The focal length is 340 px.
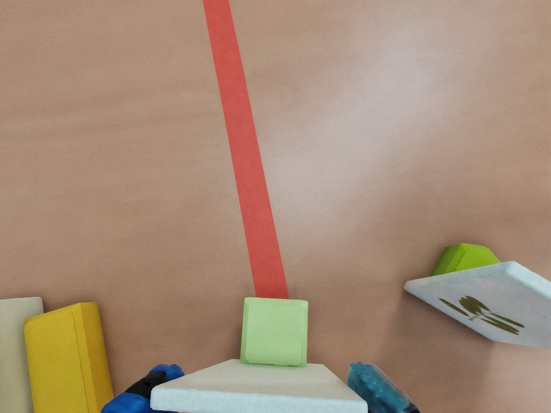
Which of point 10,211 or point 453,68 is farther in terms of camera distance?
point 453,68

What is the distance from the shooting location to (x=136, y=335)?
0.681ft

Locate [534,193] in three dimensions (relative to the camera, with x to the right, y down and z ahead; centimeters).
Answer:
(17.4, -0.9, 23.0)

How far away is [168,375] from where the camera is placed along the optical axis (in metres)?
0.110

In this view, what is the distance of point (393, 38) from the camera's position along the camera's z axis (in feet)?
0.851

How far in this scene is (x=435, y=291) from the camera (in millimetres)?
183

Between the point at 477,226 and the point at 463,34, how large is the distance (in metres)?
0.149

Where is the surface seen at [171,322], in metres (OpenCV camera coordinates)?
(-0.063, 0.071, 0.210)

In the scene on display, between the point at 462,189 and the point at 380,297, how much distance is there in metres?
0.093

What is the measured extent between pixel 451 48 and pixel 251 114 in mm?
159

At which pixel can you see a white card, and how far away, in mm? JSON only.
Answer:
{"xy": [519, 310], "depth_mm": 142}

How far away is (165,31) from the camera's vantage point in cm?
26.1

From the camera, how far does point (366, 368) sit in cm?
10.8

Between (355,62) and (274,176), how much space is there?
4.26 inches

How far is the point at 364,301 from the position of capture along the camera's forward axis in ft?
0.698

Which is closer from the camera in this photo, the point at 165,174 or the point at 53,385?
the point at 53,385

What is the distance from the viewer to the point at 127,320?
0.688ft

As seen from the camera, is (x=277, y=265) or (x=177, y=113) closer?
(x=277, y=265)
